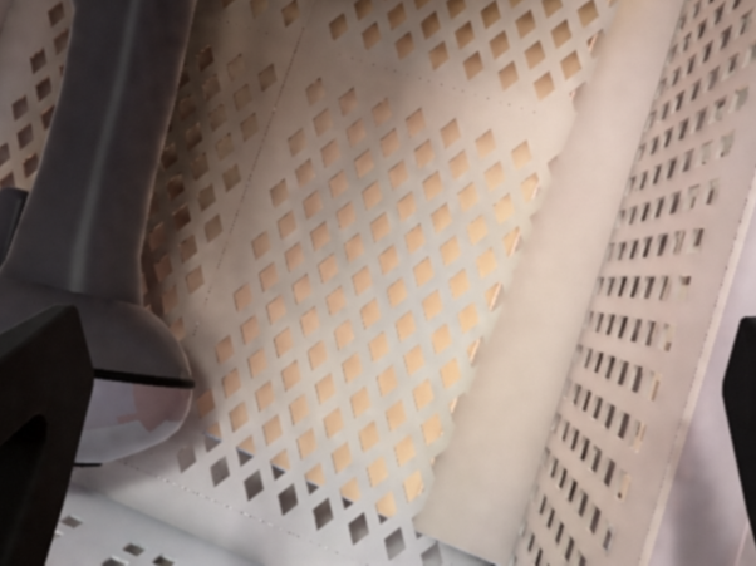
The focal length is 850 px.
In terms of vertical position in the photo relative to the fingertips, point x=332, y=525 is further down.
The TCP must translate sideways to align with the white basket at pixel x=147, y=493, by 91 millimeters left.
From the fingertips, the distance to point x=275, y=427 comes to 185 millimeters.
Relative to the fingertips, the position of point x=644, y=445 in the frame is lower.
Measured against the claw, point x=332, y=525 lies left.
